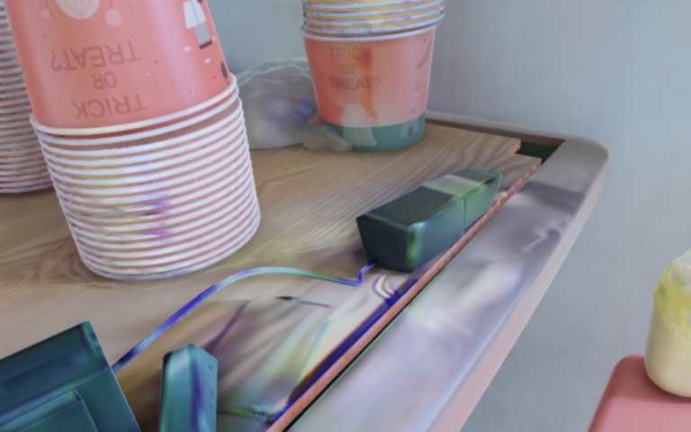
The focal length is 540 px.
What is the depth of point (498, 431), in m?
1.065
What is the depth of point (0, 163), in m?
0.590
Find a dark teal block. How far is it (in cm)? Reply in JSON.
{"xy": [181, 378], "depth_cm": 30.2}
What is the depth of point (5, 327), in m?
0.397
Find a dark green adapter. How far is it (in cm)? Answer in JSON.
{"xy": [444, 214], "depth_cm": 42.3}
